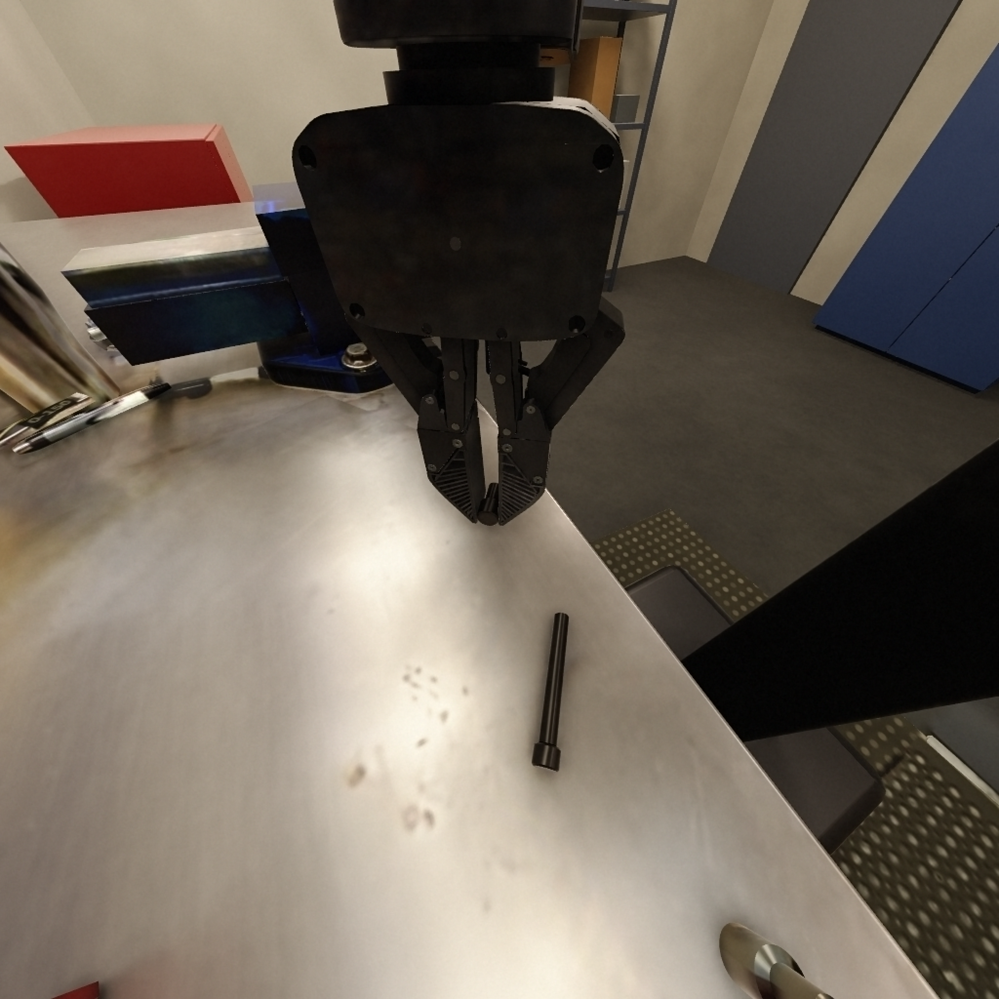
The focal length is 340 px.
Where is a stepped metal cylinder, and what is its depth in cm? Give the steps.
Location: (769, 965)
Opposite edges: (748, 993), (788, 953)
Apparent size = sqrt((788 - 748)^2 + (993 - 953)^2) = 57 px
Real size: about 1.8 cm
Depth = focal length * real size / apparent size = 340 * 1.8 / 57 = 10.7 cm
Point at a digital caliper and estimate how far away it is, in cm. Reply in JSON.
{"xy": [75, 401], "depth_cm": 24.2}
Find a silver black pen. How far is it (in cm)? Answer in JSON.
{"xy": [95, 414], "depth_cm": 30.4}
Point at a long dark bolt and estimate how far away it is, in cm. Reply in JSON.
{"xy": [542, 758], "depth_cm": 14.3}
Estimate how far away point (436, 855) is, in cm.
13.4
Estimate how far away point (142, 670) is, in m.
0.177
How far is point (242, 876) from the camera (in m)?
0.131
